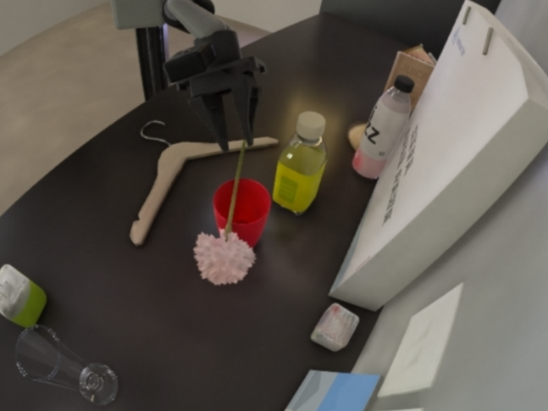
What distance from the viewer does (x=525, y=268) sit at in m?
0.13

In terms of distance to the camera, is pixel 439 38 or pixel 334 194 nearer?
pixel 334 194

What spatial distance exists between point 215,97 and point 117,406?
40.8 cm

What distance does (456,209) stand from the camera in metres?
0.22

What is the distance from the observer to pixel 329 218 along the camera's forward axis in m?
0.50

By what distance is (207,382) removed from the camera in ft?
1.11

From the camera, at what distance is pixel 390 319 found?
0.35 metres

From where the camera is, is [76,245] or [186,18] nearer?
[186,18]

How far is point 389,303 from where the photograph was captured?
15.76 inches

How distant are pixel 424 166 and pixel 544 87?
137 mm

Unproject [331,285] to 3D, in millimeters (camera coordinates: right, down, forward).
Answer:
(81, 113, 435)

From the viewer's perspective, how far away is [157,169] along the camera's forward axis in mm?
522

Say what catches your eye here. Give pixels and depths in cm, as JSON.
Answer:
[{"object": "clear tall glass", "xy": [35, 351], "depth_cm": 22.2}, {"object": "yellow drink bottle", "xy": [290, 195], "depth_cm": 46.0}, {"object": "small whitish cube", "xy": [345, 322], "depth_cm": 36.2}, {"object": "white paper bag", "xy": [496, 103], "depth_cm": 16.8}, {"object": "pink flower", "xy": [229, 252], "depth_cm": 32.9}, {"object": "beige wooden hanger", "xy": [168, 175], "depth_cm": 50.7}]

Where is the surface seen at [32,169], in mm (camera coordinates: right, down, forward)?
(-1330, -199, 1398)

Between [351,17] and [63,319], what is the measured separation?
1267 mm

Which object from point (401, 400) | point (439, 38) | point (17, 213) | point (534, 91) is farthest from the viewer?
point (439, 38)

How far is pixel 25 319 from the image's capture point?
0.31m

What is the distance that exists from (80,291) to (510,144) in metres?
0.50
